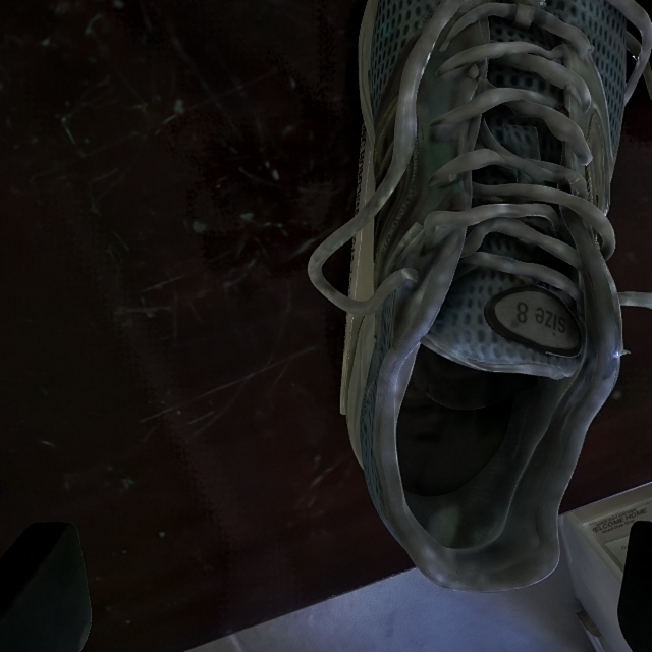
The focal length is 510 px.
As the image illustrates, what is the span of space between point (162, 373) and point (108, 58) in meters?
0.14

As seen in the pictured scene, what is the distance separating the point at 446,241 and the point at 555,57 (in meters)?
0.07

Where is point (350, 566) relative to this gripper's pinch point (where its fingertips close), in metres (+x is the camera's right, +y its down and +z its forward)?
(0.009, 0.101, 0.200)

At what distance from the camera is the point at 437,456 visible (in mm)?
231

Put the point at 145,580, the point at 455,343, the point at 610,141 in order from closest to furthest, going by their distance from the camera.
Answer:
the point at 455,343 → the point at 610,141 → the point at 145,580

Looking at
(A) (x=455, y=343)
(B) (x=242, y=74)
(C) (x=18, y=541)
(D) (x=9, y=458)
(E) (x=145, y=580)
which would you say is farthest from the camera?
(E) (x=145, y=580)

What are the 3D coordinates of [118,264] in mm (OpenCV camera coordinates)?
(-97, -29, 239)

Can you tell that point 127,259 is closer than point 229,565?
Yes

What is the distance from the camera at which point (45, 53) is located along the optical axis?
213 millimetres

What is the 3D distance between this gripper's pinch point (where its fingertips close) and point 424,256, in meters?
0.07

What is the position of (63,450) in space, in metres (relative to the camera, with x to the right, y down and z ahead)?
(-0.135, 0.064, 0.262)

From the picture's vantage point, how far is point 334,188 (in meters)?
0.24

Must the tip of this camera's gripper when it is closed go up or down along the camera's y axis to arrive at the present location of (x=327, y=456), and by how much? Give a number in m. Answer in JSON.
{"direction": "down", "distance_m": 0.031}

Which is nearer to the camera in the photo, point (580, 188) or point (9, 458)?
point (580, 188)

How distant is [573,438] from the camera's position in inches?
6.51

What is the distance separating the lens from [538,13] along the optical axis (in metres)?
0.15

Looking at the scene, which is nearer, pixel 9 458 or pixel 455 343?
pixel 455 343

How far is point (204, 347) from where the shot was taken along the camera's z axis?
0.833ft

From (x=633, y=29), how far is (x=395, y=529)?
242 mm

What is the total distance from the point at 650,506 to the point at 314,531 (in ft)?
3.75

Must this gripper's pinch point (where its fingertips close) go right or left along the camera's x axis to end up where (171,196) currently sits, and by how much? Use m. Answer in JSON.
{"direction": "left", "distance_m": 0.076}

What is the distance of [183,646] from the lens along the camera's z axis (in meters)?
0.30

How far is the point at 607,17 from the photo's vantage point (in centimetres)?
16.9

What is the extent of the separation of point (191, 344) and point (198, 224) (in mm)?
59

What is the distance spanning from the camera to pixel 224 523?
11.10 inches

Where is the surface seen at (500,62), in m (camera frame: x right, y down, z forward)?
(0.053, -0.079, 0.153)

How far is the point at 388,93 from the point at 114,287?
15.4cm
